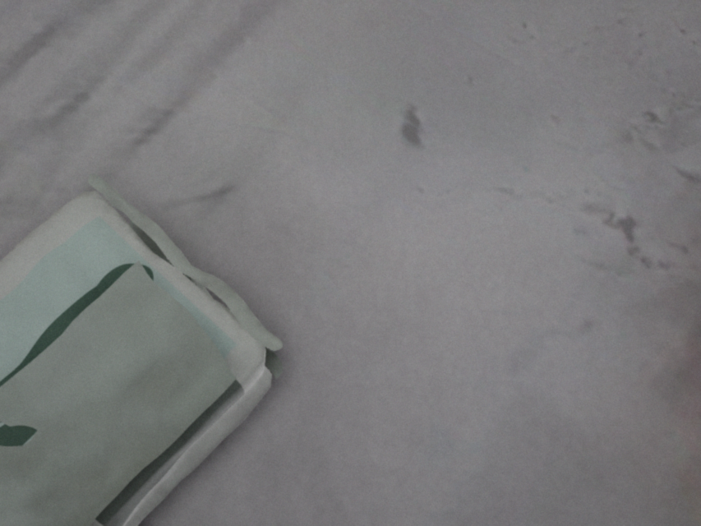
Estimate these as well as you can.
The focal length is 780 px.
The point at x=295, y=95 sits 32.4 cm from the camera.
The picture puts the point at x=657, y=306 at a depth of 29.6 cm.
In this photo, of the point at x=320, y=28 and the point at x=128, y=432, the more distant one is the point at x=320, y=28.
